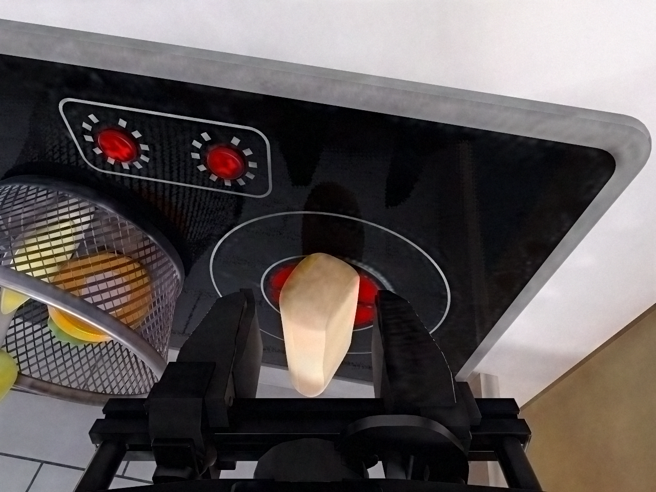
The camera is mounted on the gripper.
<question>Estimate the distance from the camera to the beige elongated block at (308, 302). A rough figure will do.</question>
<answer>14 cm.</answer>
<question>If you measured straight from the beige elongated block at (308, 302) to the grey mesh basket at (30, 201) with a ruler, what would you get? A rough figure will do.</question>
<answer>12 cm.</answer>
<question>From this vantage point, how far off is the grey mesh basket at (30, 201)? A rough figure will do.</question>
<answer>16 cm.</answer>
